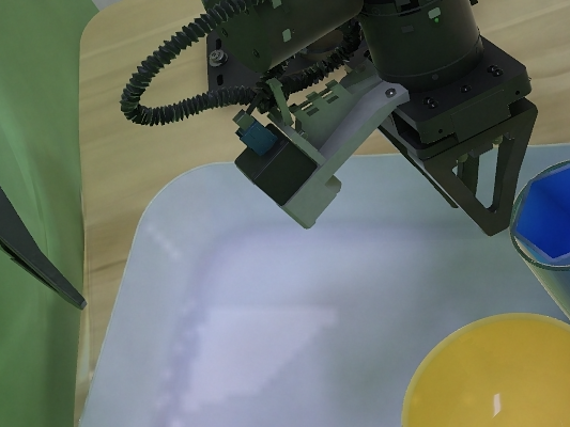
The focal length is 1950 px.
- For pixel (x=226, y=30) and pixel (x=553, y=199), whose distance to the camera is larger? Tell me briefly.
- As for pixel (x=226, y=30) and pixel (x=553, y=199), the farther away is pixel (x=553, y=199).
- What depth does the camera see pixel (x=553, y=48) at? Tell me briefly.
- From the viewpoint of this photo, pixel (x=553, y=48) is 1.31 meters away.
- Which would the camera see as farther away: pixel (x=514, y=252) or pixel (x=85, y=51)? Tell me briefly.
- From the camera's viewpoint, the farther of pixel (x=514, y=252) and pixel (x=85, y=51) is pixel (x=85, y=51).
- Tell me the distance from the viewpoint to pixel (x=221, y=348). Tell me briefly.
- Relative to the camera, pixel (x=221, y=348) sits at a depth of 1.29 meters.
- If you measured straight from pixel (x=226, y=30) to pixel (x=85, y=51) with a ruler, what would you get? Tell me briefly.
- The distance from pixel (x=226, y=30) to pixel (x=85, y=51) is 0.56 meters.
- Need depth of pixel (x=494, y=265) from the camera. Tell me briefly.
- Along the camera's viewing axis, pixel (x=494, y=265) is 1.23 meters out.
